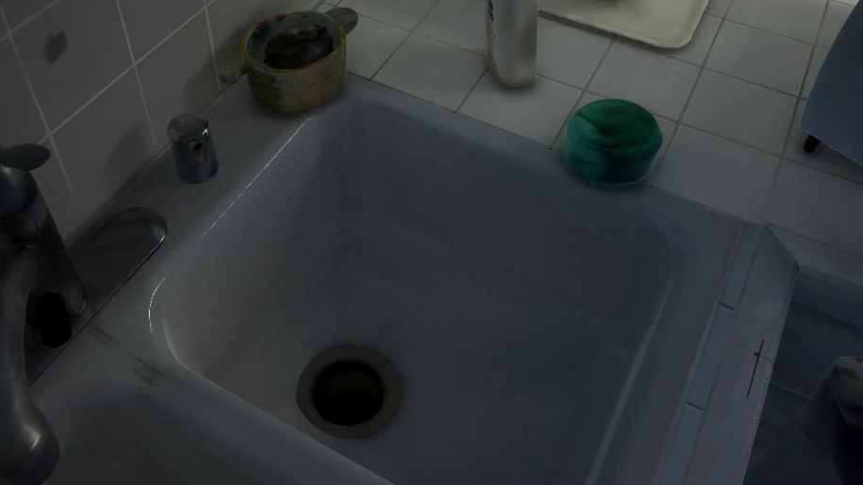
<question>Tell me if the green container seen at column 602, row 141 would slide into a 4 cm opening without touching the sides. Write 1 for yes and 0 for no.</question>
<answer>0</answer>
